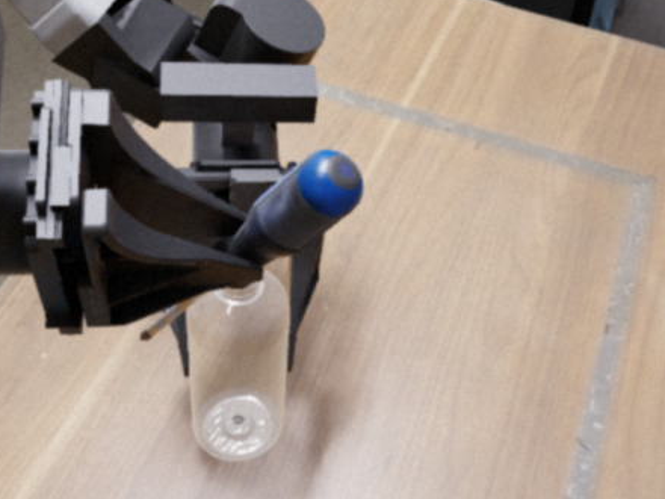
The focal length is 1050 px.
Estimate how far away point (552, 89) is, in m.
1.06
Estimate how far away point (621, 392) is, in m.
0.81
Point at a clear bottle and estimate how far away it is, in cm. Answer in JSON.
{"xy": [253, 316], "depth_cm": 62.1}
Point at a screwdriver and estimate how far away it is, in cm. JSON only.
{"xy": [287, 226], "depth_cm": 49.8}
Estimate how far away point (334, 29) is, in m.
1.09
